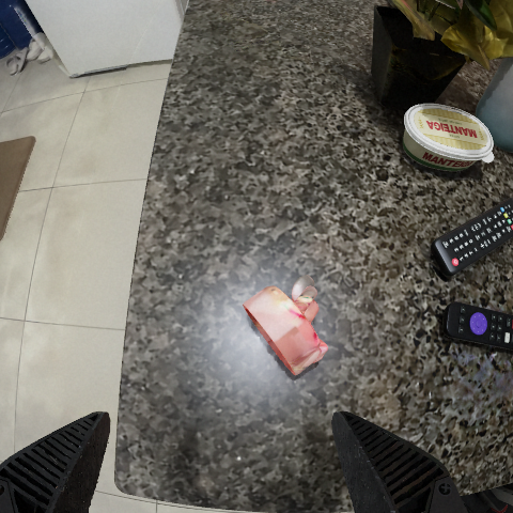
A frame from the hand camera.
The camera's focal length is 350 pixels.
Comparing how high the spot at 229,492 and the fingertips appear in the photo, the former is lower.
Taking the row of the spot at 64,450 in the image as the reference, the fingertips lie above it.
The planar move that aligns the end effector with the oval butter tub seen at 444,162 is 10.9 in to the right and 3.6 in up.
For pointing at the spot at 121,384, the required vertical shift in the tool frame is down.
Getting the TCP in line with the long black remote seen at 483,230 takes 12.2 in to the right and 0.9 in up.
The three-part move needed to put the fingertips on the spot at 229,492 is 0.4 in to the right, 8.6 in down and 3.0 in forward.
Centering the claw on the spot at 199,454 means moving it 0.8 in to the left and 7.5 in down.
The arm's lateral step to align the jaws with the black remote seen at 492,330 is 11.5 in to the right.
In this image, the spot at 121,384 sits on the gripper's left.
